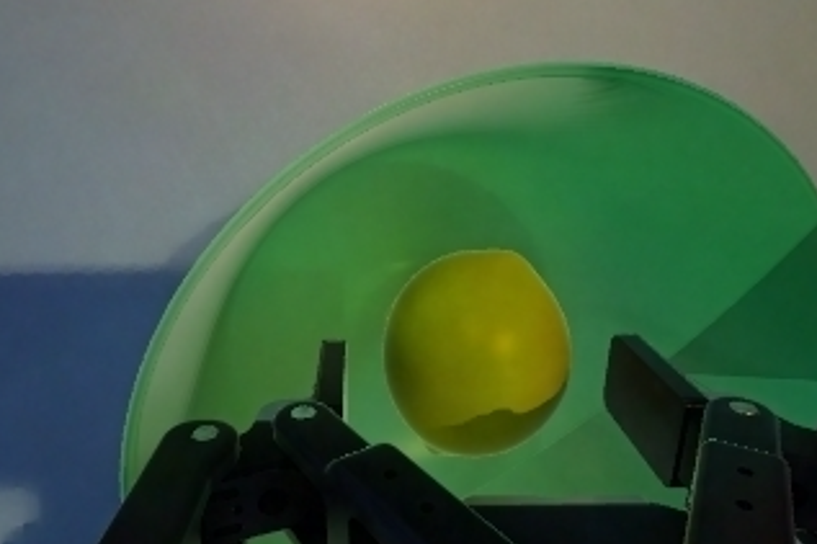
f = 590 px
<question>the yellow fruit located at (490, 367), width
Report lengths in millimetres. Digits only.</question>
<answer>51</answer>
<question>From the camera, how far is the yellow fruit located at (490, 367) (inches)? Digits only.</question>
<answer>5.8</answer>
